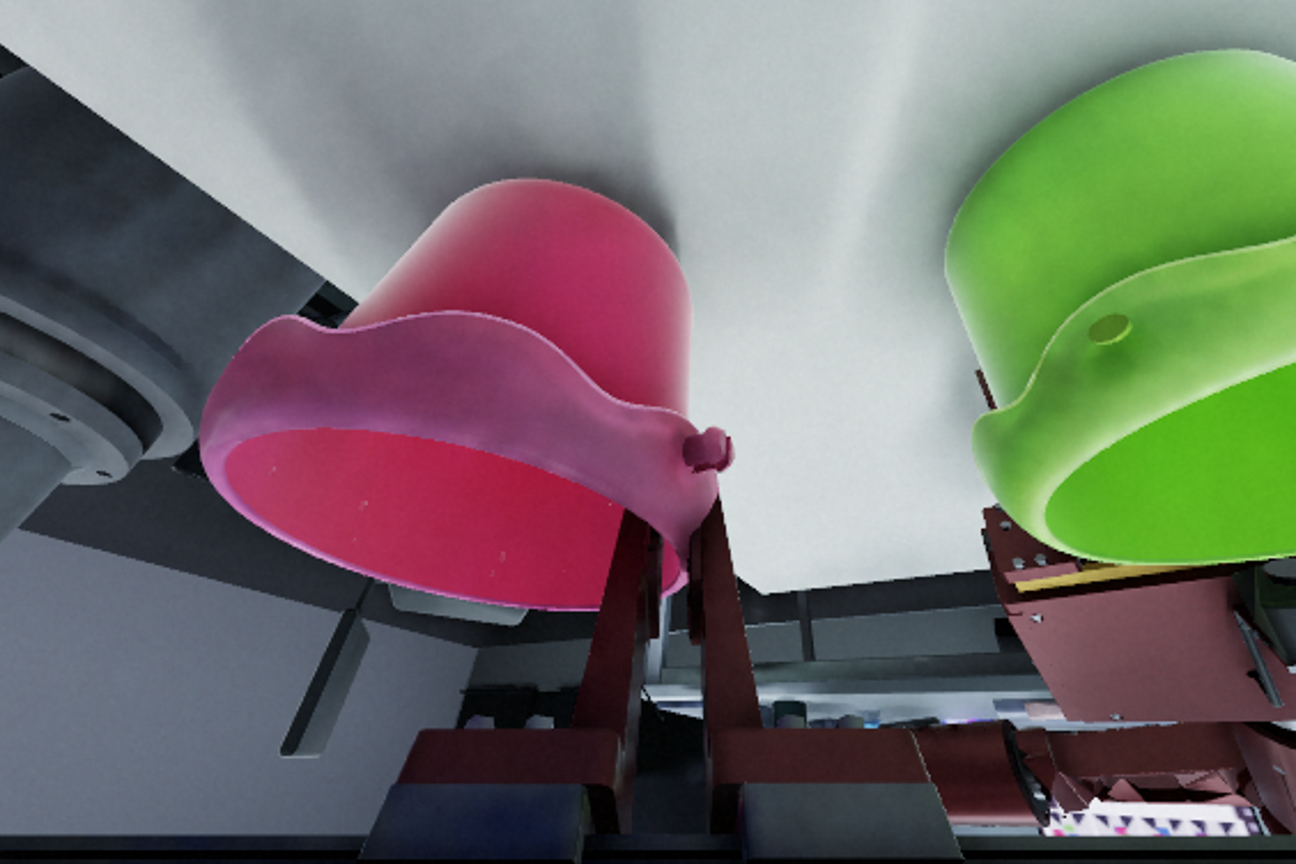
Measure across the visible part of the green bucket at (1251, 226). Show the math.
Actual size ≈ 13.5 cm
Opposite edges: (1182, 55), (1182, 564)
Apparent size = 564 − 55 = 509 px
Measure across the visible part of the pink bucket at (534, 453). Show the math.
Actual size ≈ 13.3 cm
Opposite edges: (409, 587), (566, 184)
Apparent size = √((566 − 409)² + (587 − 184)²) = 433 px
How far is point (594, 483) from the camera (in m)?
0.085
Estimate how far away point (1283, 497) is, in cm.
13.3
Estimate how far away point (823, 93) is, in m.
0.135
